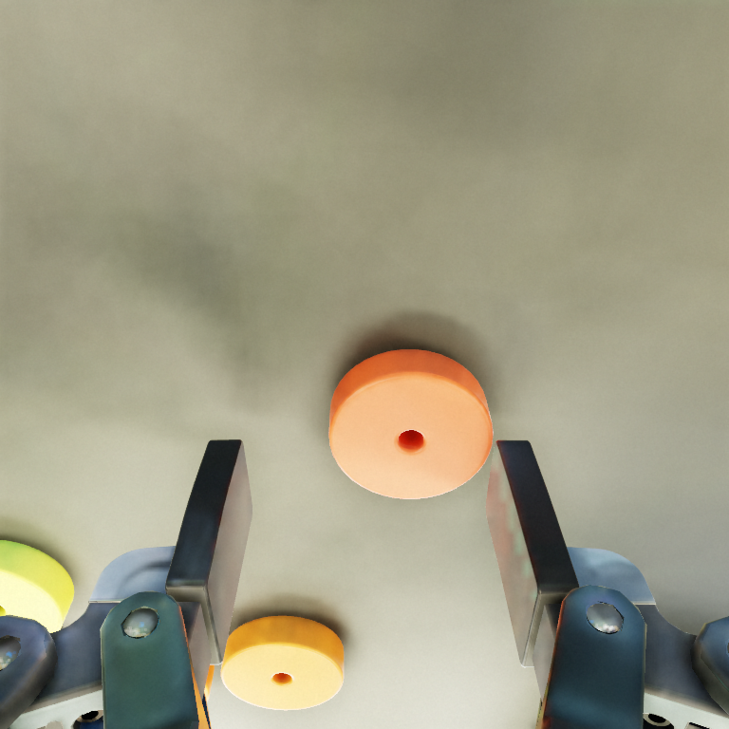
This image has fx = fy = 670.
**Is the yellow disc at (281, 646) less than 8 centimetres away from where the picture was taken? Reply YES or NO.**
NO

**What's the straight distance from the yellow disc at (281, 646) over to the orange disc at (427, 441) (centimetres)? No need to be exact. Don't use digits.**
eight centimetres

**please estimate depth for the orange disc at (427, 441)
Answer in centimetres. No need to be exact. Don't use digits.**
fourteen centimetres

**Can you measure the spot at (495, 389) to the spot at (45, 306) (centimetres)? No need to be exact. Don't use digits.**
ten centimetres

